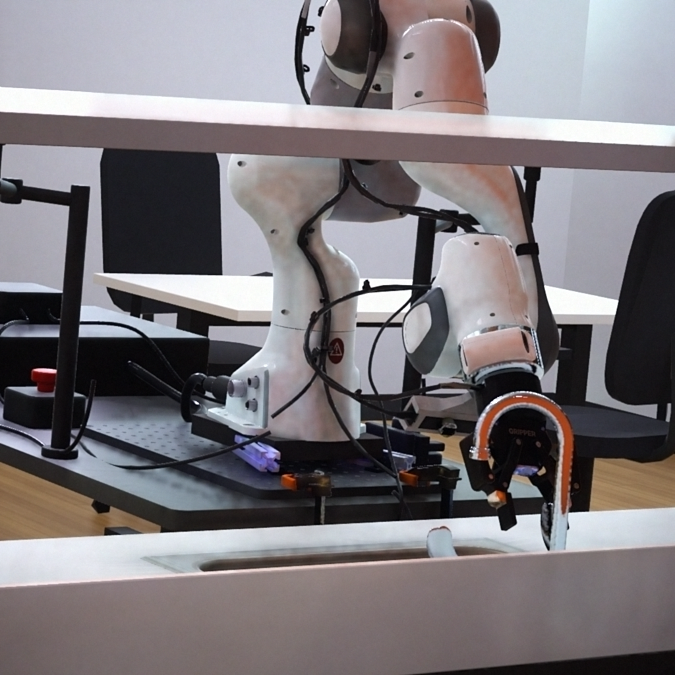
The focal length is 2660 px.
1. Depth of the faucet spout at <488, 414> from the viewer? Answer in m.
2.65 m
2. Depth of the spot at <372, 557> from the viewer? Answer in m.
3.01 m
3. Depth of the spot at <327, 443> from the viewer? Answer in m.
3.41 m
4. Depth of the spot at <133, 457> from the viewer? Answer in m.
3.47 m
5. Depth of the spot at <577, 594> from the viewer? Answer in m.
2.57 m
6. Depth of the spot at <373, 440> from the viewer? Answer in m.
3.45 m
